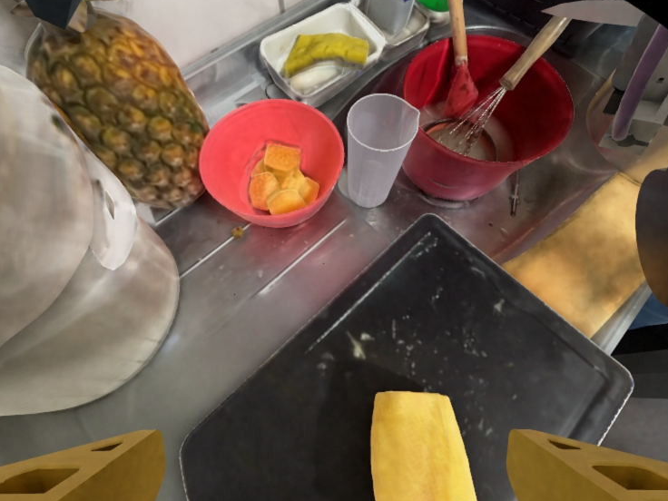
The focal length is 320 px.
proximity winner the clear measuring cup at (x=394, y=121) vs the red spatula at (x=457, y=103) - the clear measuring cup
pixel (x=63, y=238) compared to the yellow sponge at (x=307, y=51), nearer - pixel (x=63, y=238)
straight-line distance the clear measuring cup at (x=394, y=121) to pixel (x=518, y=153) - 21.0 cm
